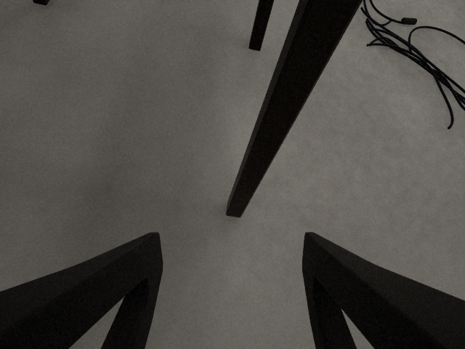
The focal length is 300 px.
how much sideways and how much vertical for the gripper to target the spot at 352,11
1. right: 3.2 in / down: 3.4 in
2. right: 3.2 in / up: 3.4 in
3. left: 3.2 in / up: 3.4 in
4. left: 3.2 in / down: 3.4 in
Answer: 2
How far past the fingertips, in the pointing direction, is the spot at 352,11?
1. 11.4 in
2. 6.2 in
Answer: 2
